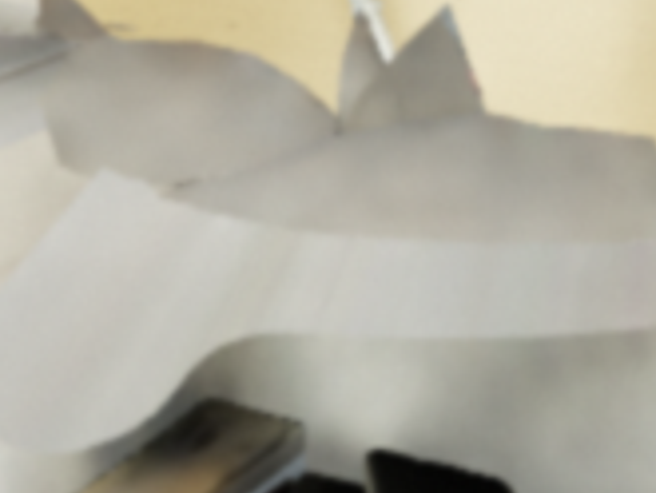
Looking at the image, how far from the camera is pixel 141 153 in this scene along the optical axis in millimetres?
186

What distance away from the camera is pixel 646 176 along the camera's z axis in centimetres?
19.8

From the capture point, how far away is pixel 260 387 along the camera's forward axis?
0.127 m

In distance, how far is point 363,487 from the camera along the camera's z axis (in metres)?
0.130

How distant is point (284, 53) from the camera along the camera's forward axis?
49.1cm
